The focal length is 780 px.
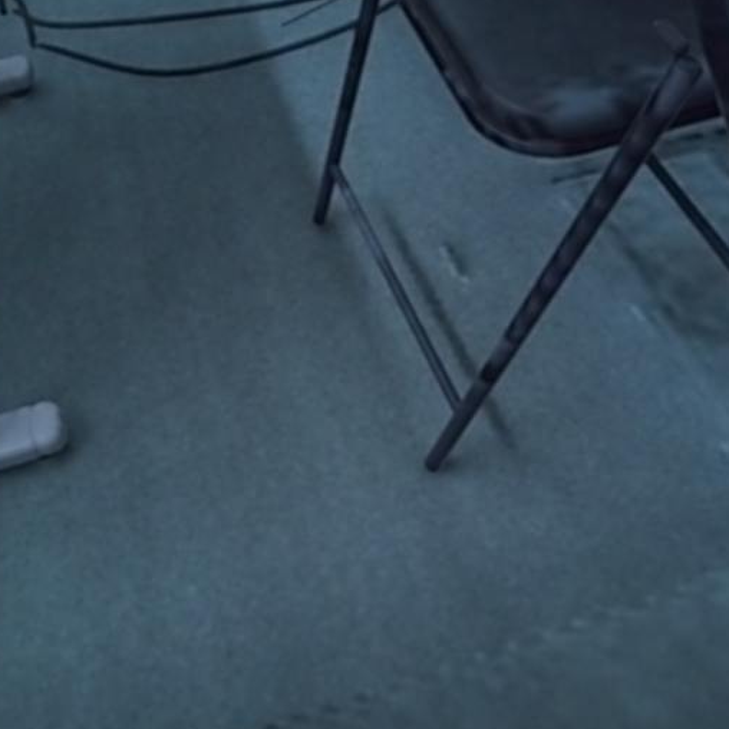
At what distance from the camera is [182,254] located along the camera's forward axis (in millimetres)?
1073

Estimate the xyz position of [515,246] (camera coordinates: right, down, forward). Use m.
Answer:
(0.200, -0.157, 1.034)

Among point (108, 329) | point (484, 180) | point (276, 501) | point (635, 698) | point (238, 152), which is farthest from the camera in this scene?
point (238, 152)

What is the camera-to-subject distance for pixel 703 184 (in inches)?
42.02

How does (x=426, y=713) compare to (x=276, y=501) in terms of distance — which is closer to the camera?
(x=426, y=713)

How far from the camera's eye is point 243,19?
1372 millimetres

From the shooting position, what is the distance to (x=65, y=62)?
1.35 m

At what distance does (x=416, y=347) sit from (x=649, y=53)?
0.47 metres

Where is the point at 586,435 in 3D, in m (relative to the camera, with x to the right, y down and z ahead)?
(0.246, 0.079, 0.875)

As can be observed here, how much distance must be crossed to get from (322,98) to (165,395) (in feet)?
1.87

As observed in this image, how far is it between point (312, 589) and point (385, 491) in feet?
0.43

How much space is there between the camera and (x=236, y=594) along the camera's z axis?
2.648ft

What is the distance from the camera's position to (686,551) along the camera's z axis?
797mm

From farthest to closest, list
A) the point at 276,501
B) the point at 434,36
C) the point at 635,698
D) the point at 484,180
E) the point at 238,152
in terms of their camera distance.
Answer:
the point at 238,152, the point at 484,180, the point at 276,501, the point at 635,698, the point at 434,36

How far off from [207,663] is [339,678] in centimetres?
13.2

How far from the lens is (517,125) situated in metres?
0.55

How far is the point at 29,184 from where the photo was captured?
117.9cm

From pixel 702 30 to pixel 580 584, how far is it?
1.739 ft

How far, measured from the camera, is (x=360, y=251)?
1.05 m

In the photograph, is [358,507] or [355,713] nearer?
[355,713]

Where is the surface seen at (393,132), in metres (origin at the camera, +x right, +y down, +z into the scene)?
(0.044, -0.351, 1.175)

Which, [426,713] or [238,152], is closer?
[426,713]

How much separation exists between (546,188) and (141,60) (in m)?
0.74
